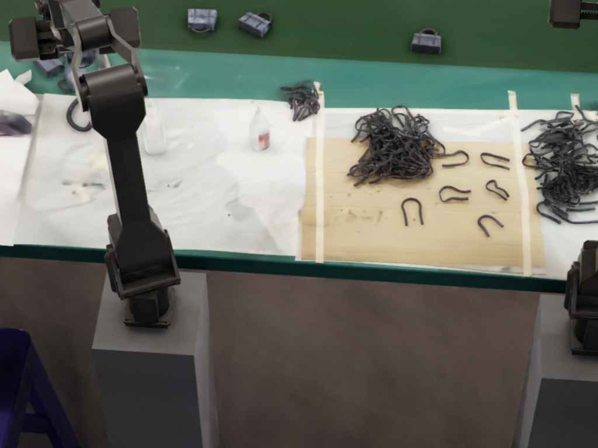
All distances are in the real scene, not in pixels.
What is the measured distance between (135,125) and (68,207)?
383 mm

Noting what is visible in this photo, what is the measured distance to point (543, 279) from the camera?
228.2cm

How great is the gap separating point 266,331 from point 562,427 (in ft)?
3.186

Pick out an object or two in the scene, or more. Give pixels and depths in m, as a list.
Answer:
- white bottle [154, 143]: 2.409 m
- doll purse [205, 18]: 2.587 m

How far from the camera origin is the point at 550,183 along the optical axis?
7.794 ft

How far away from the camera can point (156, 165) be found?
2416 millimetres

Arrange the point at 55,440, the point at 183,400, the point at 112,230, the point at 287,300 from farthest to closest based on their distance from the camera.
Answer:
the point at 287,300, the point at 55,440, the point at 183,400, the point at 112,230

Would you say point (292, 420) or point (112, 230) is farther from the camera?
point (292, 420)

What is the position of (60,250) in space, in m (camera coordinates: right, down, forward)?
(-0.341, 0.038, 2.325)

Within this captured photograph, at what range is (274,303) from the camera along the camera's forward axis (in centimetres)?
318.2

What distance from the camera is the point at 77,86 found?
1.982 m

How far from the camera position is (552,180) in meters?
2.385

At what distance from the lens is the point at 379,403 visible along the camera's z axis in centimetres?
303.7

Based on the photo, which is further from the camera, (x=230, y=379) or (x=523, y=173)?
(x=230, y=379)

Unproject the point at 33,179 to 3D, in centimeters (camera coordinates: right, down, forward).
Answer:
(-39.2, -6.5, 240.0)

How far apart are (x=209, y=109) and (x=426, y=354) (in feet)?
2.762

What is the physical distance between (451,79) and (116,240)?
0.665 metres

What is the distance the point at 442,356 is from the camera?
310.2cm
